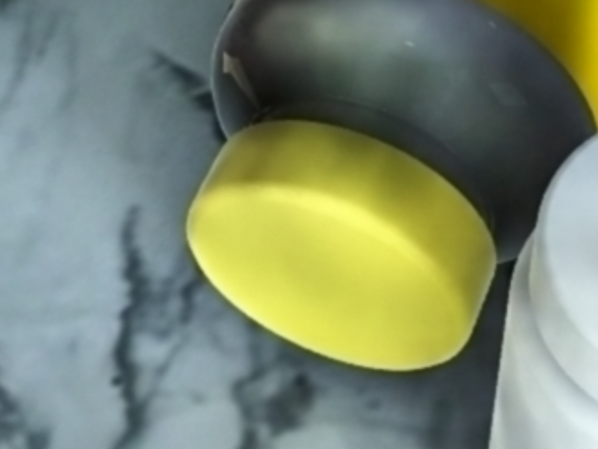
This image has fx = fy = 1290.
> By how much does the camera's distance to the point at (89, 64) exceed its distance to the point at (357, 8)? [cm] Round it. Reply in plain English.
The point at (89, 64) is 10 centimetres farther back.
> Find out if the point at (73, 166) is farther than 20 centimetres from the camera
Write 1 for yes and 0 for no.
1
> Report the depth value at the point at (311, 66). [cm] Round it. Reply in plain English.
Close to 23 centimetres.
> Would you say the point at (184, 288) or the point at (597, 439) is farther from the camera? Reply in plain English.
The point at (184, 288).
> How far does the camera sit from the point at (348, 215)? [cm] Round it. Reply in plain English.
Close to 21 centimetres.
> What's the length of the vector from the point at (597, 439) to the point at (348, 215)? [cm] Round it. Reply in plain English.
That's roughly 6 centimetres.
